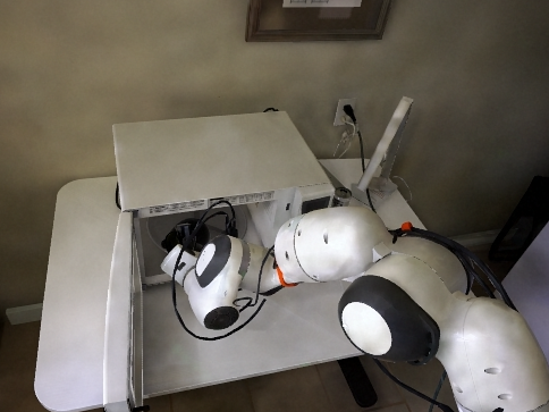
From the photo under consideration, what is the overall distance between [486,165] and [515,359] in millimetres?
1840

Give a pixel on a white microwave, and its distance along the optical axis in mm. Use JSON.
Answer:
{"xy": [185, 164], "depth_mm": 1100}

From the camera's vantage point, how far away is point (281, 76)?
1437 millimetres

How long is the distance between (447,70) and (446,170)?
556 mm

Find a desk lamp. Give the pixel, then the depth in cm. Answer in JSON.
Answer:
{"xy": [403, 109], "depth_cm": 136.2}

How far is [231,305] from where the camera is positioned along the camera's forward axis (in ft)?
2.69

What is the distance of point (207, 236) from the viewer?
1.17 metres

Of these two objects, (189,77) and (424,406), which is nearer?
(189,77)

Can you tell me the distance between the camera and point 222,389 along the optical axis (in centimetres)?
175.5

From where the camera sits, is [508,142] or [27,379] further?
[508,142]

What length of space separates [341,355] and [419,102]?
1061 millimetres

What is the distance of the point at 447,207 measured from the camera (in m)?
2.26

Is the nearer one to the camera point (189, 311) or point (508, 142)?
point (189, 311)

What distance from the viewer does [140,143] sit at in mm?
1138

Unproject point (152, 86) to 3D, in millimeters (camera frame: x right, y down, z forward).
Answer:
(-379, -370, 1321)

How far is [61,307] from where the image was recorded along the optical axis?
1.10 m

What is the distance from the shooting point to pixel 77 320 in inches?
42.47

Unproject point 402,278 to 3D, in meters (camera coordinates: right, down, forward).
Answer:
(0.152, 0.087, 0.524)

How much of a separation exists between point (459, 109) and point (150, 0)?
1.29 m
